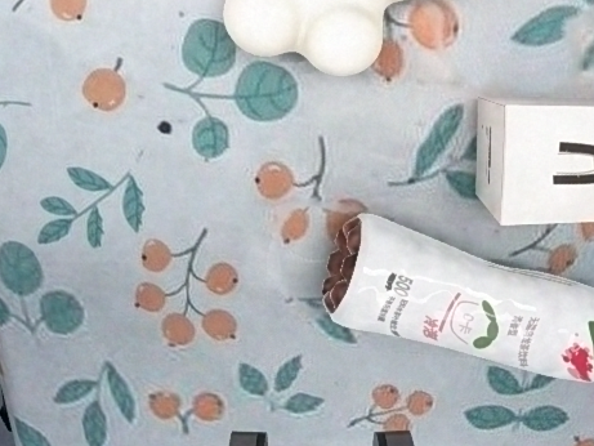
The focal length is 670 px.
Is the white box at (552, 152) nearer than 600 mm to the camera or not? (yes/no) -> Yes.
Looking at this photo, what's the depth of the white drink bottle at (495, 317) (mm)? Number only. -> 345
I'd like the distance from the camera to the point at (374, 259). [mm] Number only. -> 334
What's the distance from my viewpoint to the point at (278, 105) (mm)? Number only. -> 360
